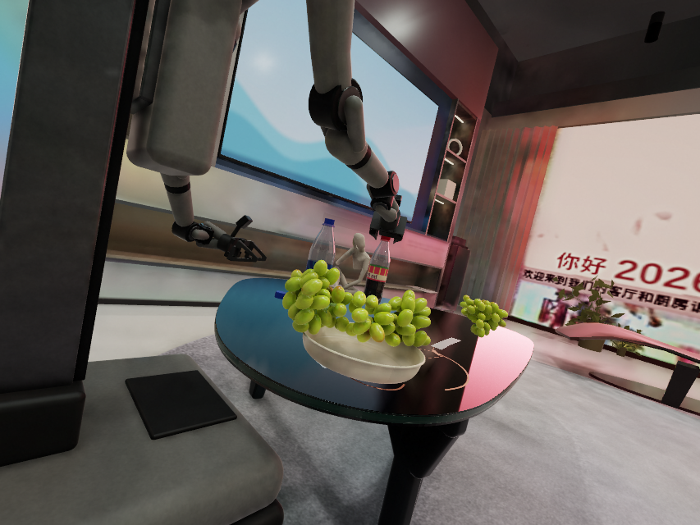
From the lens, the cola bottle near <376, 284> is about 1034 mm away.
A straight line from the green grapes near <306, 291> to the cola bottle near <376, 284> would be 611 mm long.
The distance from the camera to the green grapes near <306, 291> is 441 mm.
The depth gap between pixel <194, 415> and the farther pixel <377, 440> is 419 mm.
